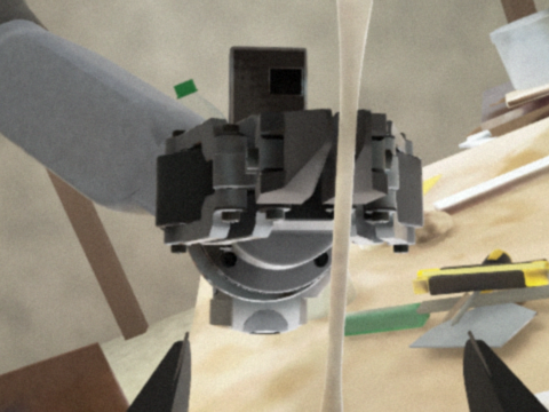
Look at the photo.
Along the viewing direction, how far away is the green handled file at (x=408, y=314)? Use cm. 75.8
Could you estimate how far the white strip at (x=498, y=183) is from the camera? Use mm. 1088
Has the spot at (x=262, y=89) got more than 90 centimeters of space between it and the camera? No.
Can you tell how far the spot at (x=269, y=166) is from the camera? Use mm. 185
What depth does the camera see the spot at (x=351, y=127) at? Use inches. 6.1
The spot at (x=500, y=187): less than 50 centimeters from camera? No.
